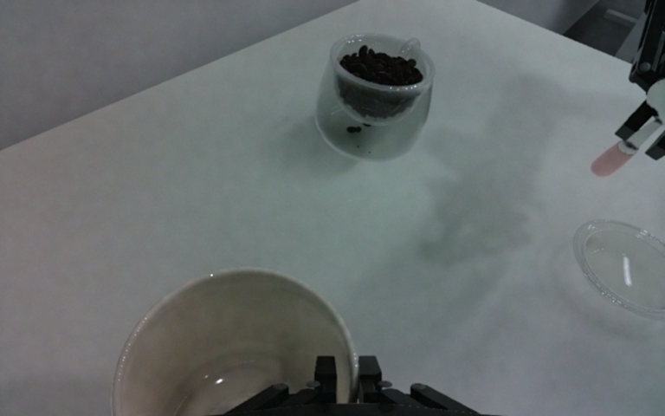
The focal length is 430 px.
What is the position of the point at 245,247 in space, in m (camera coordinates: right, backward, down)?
(-0.064, -0.319, 0.029)

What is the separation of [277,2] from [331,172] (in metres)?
0.280

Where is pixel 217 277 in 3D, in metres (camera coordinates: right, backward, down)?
(-0.043, -0.162, 0.026)

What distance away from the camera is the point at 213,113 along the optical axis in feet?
1.379

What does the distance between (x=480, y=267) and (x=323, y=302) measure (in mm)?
211

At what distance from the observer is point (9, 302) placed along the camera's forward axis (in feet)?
0.881

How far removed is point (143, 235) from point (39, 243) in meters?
0.067

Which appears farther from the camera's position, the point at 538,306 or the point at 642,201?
the point at 642,201

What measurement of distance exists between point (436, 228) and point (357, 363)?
0.743 feet

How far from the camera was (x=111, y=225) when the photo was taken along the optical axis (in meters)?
0.317

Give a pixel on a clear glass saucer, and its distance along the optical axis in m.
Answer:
[615,249], 0.361 m

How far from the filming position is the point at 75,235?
308 millimetres

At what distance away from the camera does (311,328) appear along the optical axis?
189 millimetres

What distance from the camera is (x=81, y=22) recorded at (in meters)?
0.368

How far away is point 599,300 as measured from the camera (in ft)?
1.077

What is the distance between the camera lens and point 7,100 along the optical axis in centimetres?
35.5

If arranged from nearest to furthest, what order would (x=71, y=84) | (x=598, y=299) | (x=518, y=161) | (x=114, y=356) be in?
1. (x=114, y=356)
2. (x=598, y=299)
3. (x=71, y=84)
4. (x=518, y=161)
